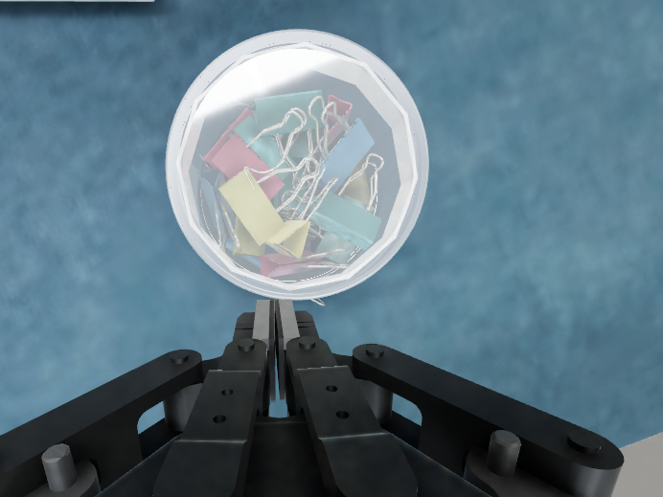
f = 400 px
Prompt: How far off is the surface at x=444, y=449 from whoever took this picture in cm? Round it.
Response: The z-distance from the camera to the surface at x=444, y=449 is 9cm.

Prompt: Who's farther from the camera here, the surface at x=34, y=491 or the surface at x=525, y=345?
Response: Ranking the surface at x=34, y=491 and the surface at x=525, y=345 by depth, the farther comes out as the surface at x=525, y=345.

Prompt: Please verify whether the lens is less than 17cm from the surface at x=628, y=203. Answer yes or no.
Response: no

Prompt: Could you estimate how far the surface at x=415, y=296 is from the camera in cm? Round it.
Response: The picture puts the surface at x=415, y=296 at a depth of 24cm.

